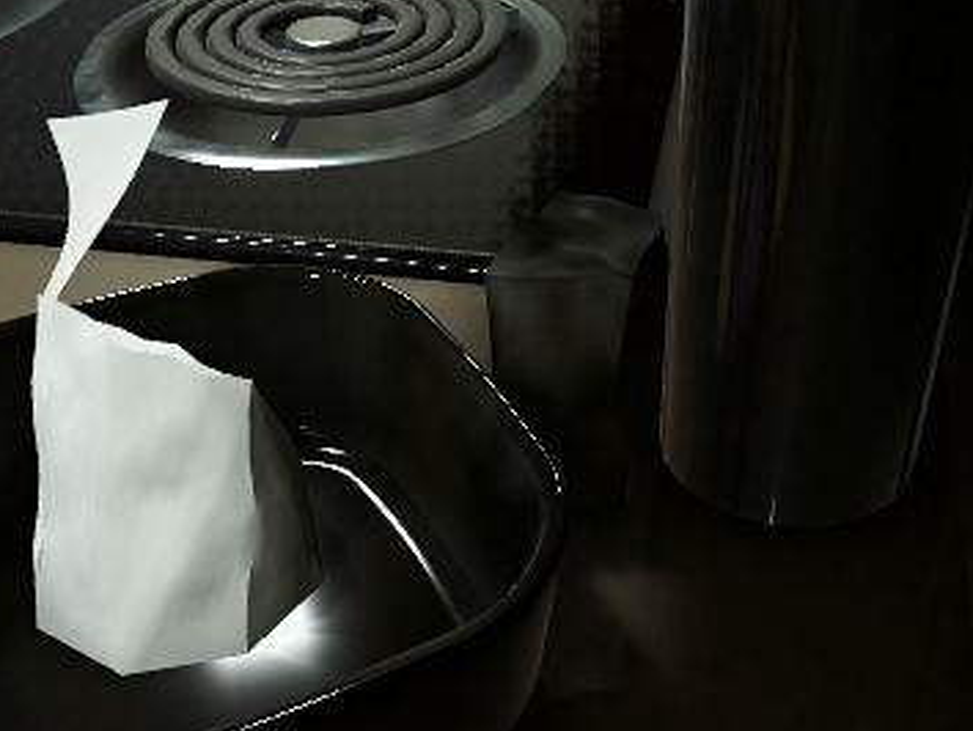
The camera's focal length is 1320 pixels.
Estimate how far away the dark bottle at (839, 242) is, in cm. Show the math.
Real size ≈ 6.1 cm
Edge pixels: (670, 233), (961, 250)
Apparent size = √((961 − 670)² + (250 − 233)²) = 291 px
Distance from the camera = focal length × real size ÷ apparent size = 1320 × 6.1 ÷ 291 = 27.7 cm
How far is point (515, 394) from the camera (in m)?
0.282
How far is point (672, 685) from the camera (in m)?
0.272
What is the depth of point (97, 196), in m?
0.313
